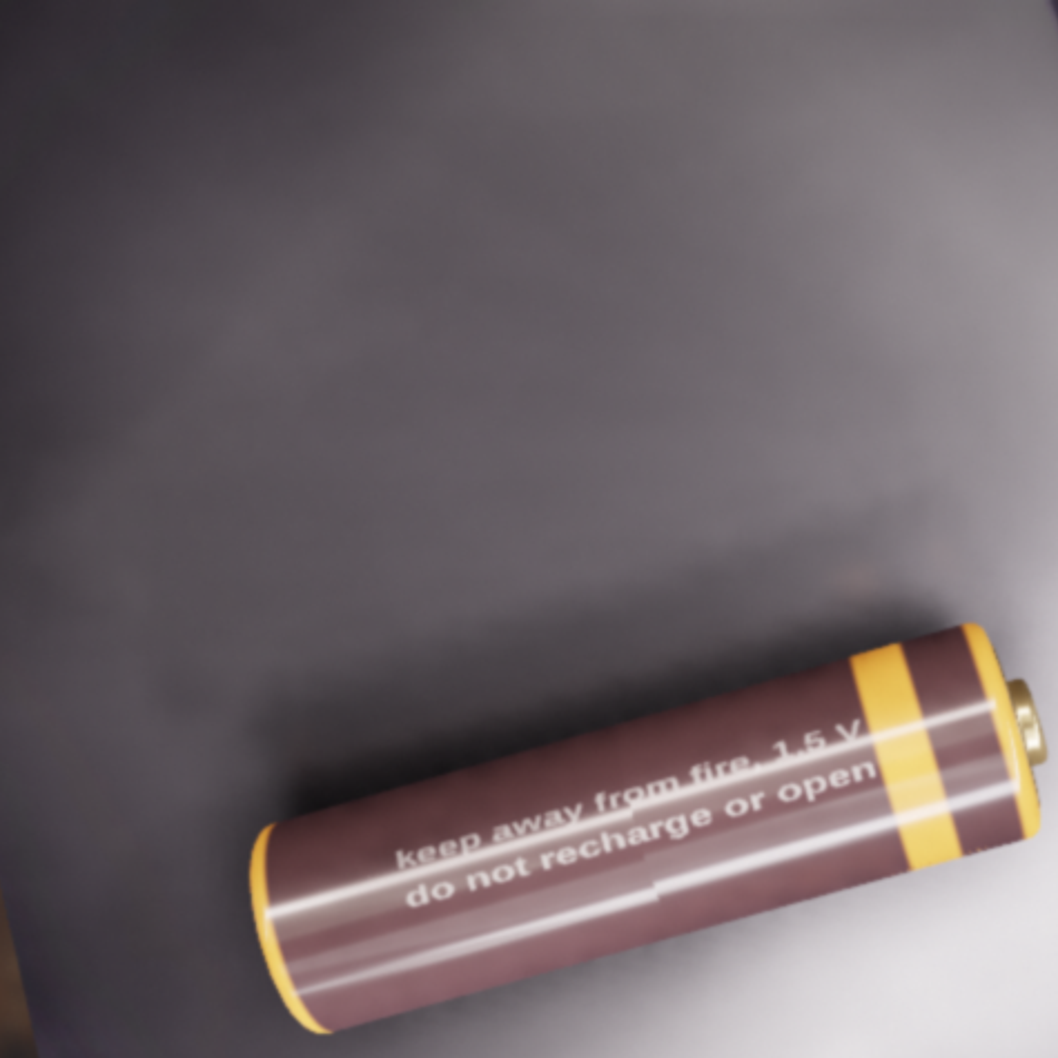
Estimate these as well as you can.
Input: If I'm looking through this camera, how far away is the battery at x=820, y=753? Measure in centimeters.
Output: About 12.4 centimeters
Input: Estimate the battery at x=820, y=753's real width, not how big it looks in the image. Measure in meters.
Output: About 0.014 meters
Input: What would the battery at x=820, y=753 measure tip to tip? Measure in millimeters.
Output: About 50 millimeters
